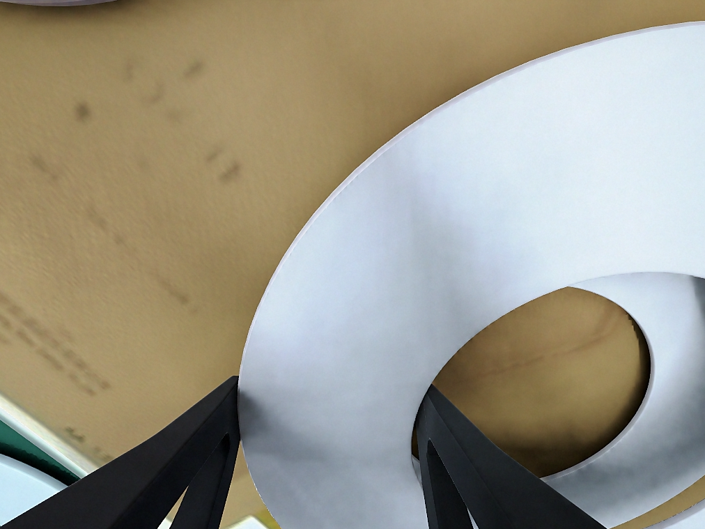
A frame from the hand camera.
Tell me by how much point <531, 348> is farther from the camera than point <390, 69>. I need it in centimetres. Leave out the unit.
4.0
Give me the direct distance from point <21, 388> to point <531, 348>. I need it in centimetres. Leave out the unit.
21.3
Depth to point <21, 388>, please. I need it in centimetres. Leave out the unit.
15.5
